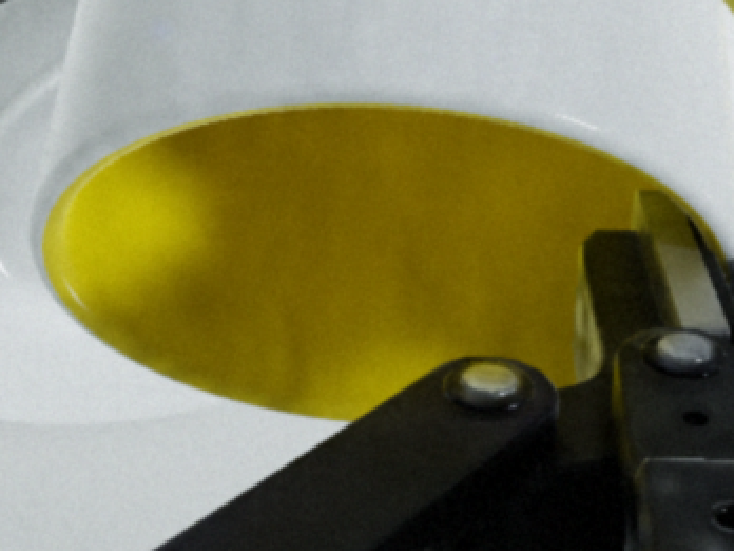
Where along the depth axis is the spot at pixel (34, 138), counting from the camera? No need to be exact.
I'd estimate 31 cm.

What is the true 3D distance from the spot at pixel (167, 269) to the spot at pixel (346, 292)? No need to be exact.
Estimated: 3 cm.

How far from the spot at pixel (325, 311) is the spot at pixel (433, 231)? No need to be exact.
Estimated: 2 cm.

